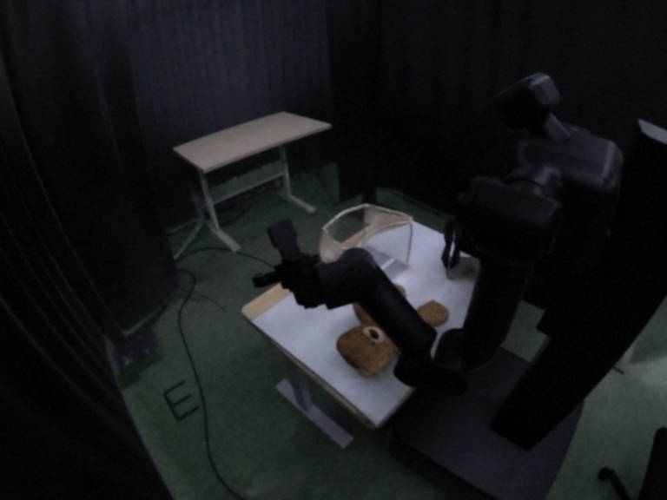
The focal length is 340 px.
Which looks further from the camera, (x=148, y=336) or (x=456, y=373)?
(x=148, y=336)

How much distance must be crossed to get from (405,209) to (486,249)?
7.471 ft

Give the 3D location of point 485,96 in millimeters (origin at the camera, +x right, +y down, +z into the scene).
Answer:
(862, -866, 1683)

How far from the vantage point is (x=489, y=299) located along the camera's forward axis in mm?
493

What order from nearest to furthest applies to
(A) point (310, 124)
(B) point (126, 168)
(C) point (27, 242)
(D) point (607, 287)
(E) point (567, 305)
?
(D) point (607, 287) < (E) point (567, 305) < (C) point (27, 242) < (B) point (126, 168) < (A) point (310, 124)

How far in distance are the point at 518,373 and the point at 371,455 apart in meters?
0.678

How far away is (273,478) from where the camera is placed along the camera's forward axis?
117.3 cm

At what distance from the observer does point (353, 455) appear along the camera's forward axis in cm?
125.0

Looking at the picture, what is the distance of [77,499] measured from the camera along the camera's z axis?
1.334 ft

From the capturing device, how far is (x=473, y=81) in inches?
65.59

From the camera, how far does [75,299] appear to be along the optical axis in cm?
127.6

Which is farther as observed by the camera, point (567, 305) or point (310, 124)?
point (310, 124)

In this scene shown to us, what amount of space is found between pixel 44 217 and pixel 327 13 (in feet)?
6.080

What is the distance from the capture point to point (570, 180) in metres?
0.456

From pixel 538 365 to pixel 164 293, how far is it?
76.21 inches

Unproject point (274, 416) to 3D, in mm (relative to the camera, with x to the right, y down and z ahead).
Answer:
(-267, 747, 1409)

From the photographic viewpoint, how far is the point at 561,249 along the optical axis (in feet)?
1.709

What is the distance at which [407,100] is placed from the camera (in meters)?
2.086

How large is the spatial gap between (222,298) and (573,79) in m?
2.283

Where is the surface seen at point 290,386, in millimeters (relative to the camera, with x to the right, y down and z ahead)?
(-199, 634, 1502)

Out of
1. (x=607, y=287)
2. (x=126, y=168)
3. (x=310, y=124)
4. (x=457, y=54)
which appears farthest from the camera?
(x=310, y=124)

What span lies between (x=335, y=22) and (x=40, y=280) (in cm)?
200.0

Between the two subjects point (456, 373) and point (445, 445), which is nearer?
point (456, 373)
